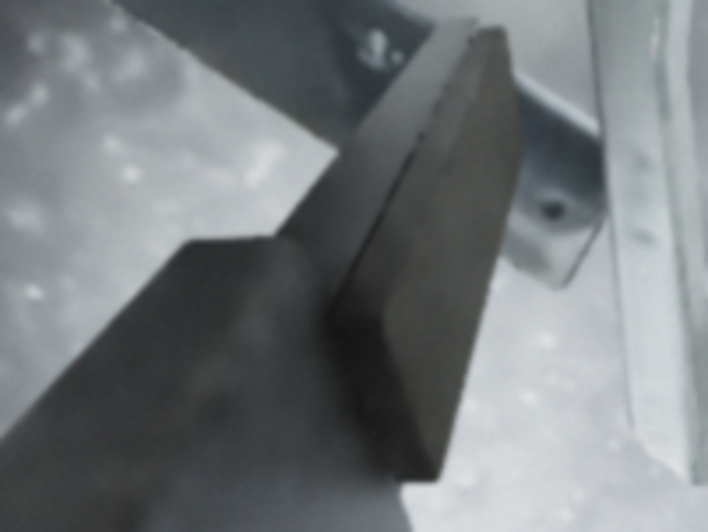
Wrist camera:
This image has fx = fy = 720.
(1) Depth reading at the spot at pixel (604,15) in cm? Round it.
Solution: ~9cm
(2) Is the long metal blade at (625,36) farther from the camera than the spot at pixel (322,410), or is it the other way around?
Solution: the long metal blade at (625,36)
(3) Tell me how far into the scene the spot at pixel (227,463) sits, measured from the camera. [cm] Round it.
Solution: ~4cm
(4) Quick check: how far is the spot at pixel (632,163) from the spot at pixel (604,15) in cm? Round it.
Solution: ~2cm
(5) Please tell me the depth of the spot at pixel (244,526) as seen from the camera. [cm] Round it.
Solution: ~4cm
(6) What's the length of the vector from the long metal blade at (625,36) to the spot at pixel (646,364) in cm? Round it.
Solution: ~5cm
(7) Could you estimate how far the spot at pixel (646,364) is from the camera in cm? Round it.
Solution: ~10cm
